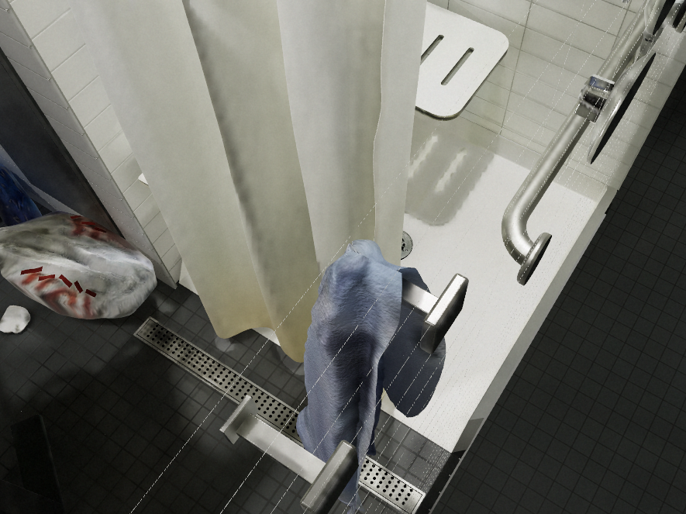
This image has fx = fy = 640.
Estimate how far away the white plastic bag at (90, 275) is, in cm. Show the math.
Actual span ≈ 42.4 cm
Edges: (6, 226), (140, 305)
Span in the image = √((140 - 6)² + (305 - 226)²) = 156 px
Depth = focal length · actual span / span in the image = 640 · 42.4 / 156 = 173.9 cm
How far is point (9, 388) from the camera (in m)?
1.769
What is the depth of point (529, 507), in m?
1.613
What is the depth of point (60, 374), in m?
1.788
